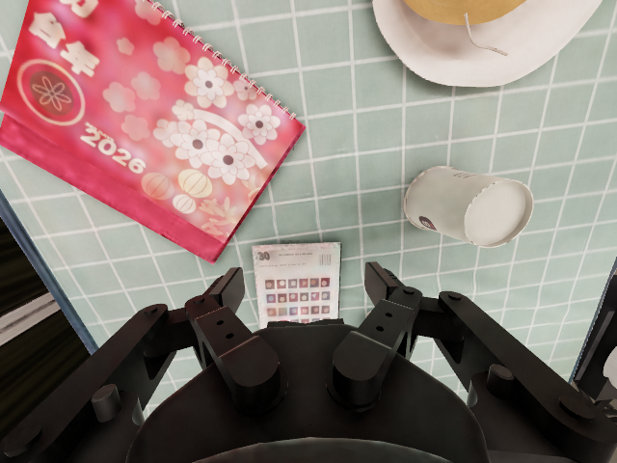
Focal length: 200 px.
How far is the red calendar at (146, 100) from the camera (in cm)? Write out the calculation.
Real span ≈ 17.7 cm
Endpoints: (93, 196), (188, 27)
Apparent span = √((188 - 93)² + (196 - 27)²) = 194 px
Distance = focal length · real span / apparent span = 200 · 17.7 / 194 = 18.2 cm
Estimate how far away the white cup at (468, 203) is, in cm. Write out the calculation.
Real span ≈ 5.8 cm
Endpoints: (461, 240), (475, 172)
Apparent span = √((475 - 461)² + (240 - 172)²) = 69 px
Distance = focal length · real span / apparent span = 200 · 5.8 / 69 = 16.8 cm
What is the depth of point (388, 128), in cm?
20.4
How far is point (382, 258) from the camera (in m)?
0.250
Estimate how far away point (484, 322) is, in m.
0.077
